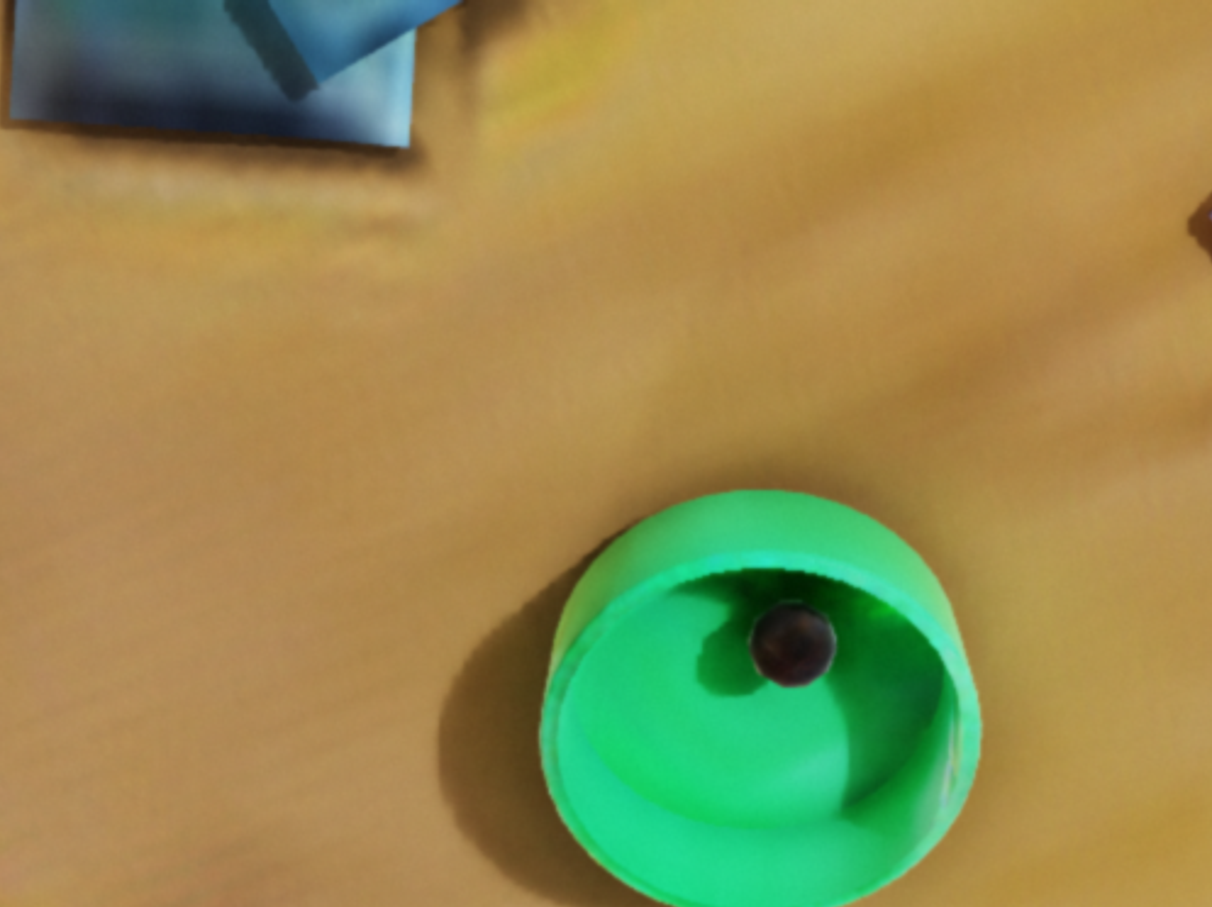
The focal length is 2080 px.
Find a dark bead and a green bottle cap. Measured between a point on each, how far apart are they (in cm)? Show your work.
Dark bead: pixel (793, 659), depth: about 14.1 cm
Green bottle cap: pixel (803, 813), depth: about 15.6 cm
Offset across the image: about 1.1 cm
Depth offset = 15.6 - 14.1 = 1.5 cm
Straight-line distance = sqrt(offset across the image^2 + depth offset^2) = sqrt(1.1^2 + 1.5^2) = 1.9 cm
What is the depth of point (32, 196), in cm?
13.2
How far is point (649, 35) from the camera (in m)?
0.13
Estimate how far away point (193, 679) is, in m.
0.15
